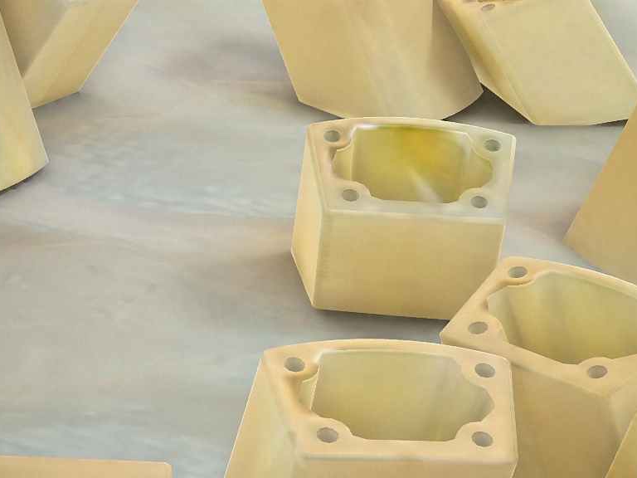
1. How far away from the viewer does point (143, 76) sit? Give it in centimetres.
63.0 centimeters
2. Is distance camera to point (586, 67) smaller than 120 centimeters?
Yes
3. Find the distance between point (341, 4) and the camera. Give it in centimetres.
61.1 centimeters
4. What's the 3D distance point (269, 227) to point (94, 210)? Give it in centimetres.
3.3 centimeters
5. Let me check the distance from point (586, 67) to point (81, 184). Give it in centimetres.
11.8 centimeters
